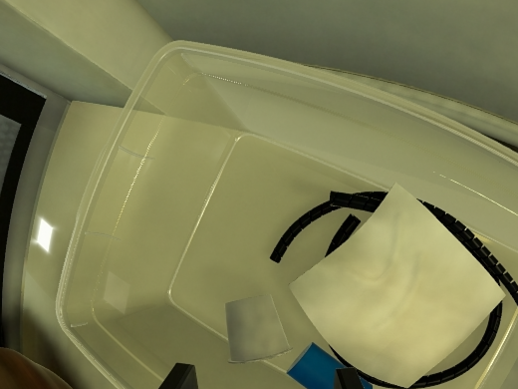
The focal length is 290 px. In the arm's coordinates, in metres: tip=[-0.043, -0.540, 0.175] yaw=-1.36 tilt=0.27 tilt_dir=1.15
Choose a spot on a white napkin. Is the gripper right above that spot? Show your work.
White napkin: at (392, 333)
Spot straight below the gripper: (309, 314)
Offset right in the picture ≈ 0.063 m
Offset up in the picture ≈ -0.017 m
Picture right, in the arm's axes = (cos(yaw), sin(yaw)) = (cos(-1.36), sin(-1.36)) = (0.209, -0.978)
Picture up, in the arm's axes = (-sin(yaw), cos(yaw)) = (0.978, 0.209)
Move = offset right × picture right + offset up × picture up = 0.063 × (0.209, -0.978) + (-0.017) × (0.978, 0.209) = (-0.003, -0.065) m
New position = tip + move = (-0.043, -0.540) + (-0.003, -0.065) = (-0.046, -0.605) m
Distance to move = √((-0.003)² + (-0.065)²) = 0.065 m
Lined up (within 0.02 m)? 0.065 ≥ 0.02, so no
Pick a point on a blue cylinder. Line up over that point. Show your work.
Blue cylinder: at (316, 368)
Spot straight below the gripper: (309, 314)
Offset right in the picture ≈ 0.008 m
Offset up in the picture ≈ -0.036 m
Picture right, in the arm's axes = (cos(yaw), sin(yaw)) = (cos(-1.36), sin(-1.36)) = (0.209, -0.978)
Picture up, in the arm's axes = (-sin(yaw), cos(yaw)) = (0.978, 0.209)
Move = offset right × picture right + offset up × picture up = 0.008 × (0.209, -0.978) + (-0.036) × (0.978, 0.209) = (-0.034, -0.015) m
New position = tip + move = (-0.043, -0.540) + (-0.034, -0.015) = (-0.077, -0.555) m
Distance to move = √((-0.034)² + (-0.015)²) = 0.037 m
Already lined up (within 0.02 m)? 0.037 ≥ 0.02, so no
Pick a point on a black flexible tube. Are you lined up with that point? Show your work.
Black flexible tube: at (477, 248)
Spot straight below the gripper: (309, 314)
Offset right in the picture ≈ 0.129 m
Offset up in the picture ≈ 0.044 m
Picture right, in the arm's axes = (cos(yaw), sin(yaw)) = (cos(-1.36), sin(-1.36)) = (0.209, -0.978)
Picture up, in the arm's axes = (-sin(yaw), cos(yaw)) = (0.978, 0.209)
Move = offset right × picture right + offset up × picture up = 0.129 × (0.209, -0.978) + 0.044 × (0.978, 0.209) = (0.070, -0.117) m
New position = tip + move = (-0.043, -0.540) + (0.070, -0.117) = (0.027, -0.657) m
Distance to move = √(0.070² + (-0.117)²) = 0.136 m
Lined up (within 0.02 m)? 0.136 ≥ 0.02, so no
